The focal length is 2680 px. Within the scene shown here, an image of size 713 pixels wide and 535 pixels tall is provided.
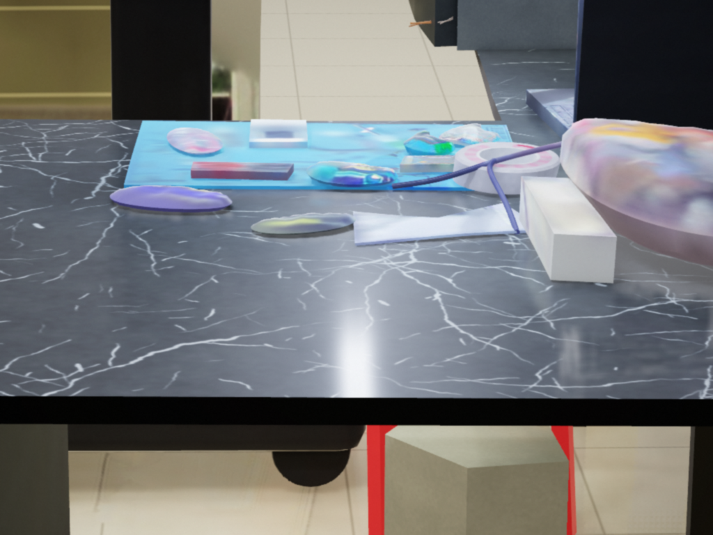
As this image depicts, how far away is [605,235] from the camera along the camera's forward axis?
2.754m

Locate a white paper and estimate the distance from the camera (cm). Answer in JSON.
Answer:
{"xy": [495, 215], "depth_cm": 300.6}

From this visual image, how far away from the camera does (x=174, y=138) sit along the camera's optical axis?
3319mm

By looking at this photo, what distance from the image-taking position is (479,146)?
10.441 feet

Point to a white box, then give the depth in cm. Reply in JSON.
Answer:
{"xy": [576, 256], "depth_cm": 276.0}

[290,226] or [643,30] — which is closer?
[290,226]

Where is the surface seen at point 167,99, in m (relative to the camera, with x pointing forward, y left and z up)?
(4.425, 0.312, 0.277)

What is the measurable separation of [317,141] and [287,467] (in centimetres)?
120.2

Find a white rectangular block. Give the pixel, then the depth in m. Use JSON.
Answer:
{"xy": [267, 136], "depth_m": 3.323}

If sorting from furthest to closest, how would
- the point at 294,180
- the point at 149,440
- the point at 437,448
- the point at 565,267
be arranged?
the point at 149,440 → the point at 437,448 → the point at 294,180 → the point at 565,267

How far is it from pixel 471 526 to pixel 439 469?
0.095 metres

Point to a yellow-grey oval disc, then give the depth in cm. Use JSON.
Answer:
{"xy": [290, 228], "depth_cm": 293.4}

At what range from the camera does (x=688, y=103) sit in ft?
10.888

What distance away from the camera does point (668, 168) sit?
9.470 feet

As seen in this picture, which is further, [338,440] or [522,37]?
[338,440]

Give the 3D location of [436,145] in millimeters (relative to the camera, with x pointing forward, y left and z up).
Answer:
(3251, -97, 147)

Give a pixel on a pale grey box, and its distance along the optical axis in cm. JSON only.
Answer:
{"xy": [414, 167], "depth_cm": 318.7}

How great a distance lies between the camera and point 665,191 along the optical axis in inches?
110.99

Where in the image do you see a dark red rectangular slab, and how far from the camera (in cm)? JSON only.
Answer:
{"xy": [255, 174], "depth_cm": 314.7}

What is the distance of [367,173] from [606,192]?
376mm

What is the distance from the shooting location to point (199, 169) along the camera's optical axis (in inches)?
124.07

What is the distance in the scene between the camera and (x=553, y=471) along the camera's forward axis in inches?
152.08

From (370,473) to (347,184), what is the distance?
1.195 metres
